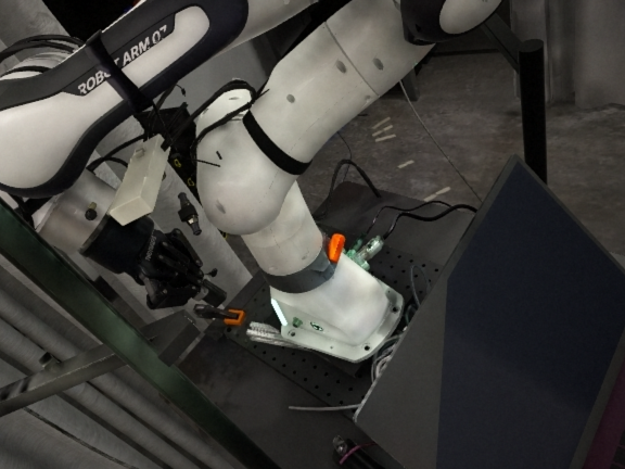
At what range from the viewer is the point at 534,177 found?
1.906 feet

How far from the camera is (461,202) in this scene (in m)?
2.197

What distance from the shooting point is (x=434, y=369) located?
1.559 feet

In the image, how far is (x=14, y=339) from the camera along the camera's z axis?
0.897 metres

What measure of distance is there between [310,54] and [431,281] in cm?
46.1

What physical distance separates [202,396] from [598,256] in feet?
1.506

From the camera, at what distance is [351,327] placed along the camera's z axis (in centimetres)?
78.6

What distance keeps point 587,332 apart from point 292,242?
0.374m

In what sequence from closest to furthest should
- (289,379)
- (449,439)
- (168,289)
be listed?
(449,439)
(168,289)
(289,379)

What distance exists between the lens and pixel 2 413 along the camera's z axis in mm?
510

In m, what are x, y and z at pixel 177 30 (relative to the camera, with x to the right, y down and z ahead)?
(-0.103, -0.155, 0.386)

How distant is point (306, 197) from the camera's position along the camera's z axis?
2.550 m

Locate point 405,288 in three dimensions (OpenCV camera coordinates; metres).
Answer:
(0.158, 0.092, 0.898)

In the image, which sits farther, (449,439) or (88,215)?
(88,215)

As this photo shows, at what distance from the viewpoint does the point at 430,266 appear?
35.88 inches

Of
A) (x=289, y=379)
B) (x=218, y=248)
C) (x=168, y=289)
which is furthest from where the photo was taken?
(x=218, y=248)

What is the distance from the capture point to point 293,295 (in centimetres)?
80.2

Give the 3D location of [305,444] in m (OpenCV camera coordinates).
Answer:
(-0.012, 0.319, 0.784)

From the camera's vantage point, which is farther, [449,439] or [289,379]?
[289,379]

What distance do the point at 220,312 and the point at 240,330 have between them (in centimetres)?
5.3

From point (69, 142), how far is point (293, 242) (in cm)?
39.3

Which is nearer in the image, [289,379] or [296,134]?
[296,134]

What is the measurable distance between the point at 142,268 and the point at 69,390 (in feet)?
1.986
